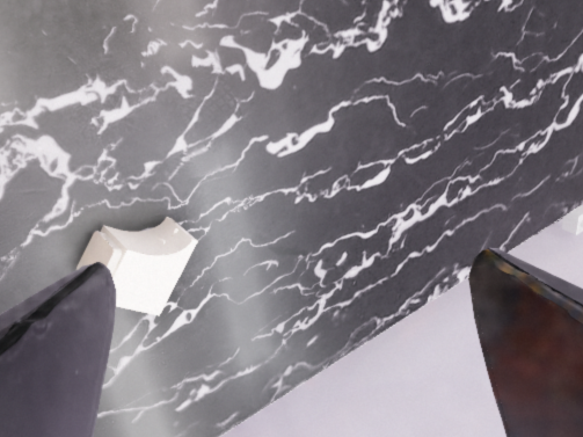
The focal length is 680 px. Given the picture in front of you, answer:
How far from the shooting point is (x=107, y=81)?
33.9cm

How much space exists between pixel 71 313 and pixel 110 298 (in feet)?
0.082

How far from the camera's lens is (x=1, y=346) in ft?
0.320

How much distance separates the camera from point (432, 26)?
18.12 inches

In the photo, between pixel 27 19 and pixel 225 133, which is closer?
pixel 27 19

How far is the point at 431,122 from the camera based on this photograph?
1.638ft

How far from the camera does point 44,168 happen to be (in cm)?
33.7

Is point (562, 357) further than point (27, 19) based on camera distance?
No

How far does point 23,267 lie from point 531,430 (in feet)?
0.969

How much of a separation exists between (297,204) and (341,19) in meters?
0.121

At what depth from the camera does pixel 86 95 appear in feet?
1.101

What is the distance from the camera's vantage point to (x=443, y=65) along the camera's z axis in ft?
1.581

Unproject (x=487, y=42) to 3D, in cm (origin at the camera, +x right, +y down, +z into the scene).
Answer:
(14.4, -12.9, 50.0)

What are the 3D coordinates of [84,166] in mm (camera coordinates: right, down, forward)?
(-107, -27, 350)

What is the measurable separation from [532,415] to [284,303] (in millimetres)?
368

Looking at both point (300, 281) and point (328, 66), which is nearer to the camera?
point (328, 66)

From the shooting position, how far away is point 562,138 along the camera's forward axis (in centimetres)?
61.6

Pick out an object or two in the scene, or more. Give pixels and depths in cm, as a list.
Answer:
- white toy brick [152, 262]: 35.9 cm
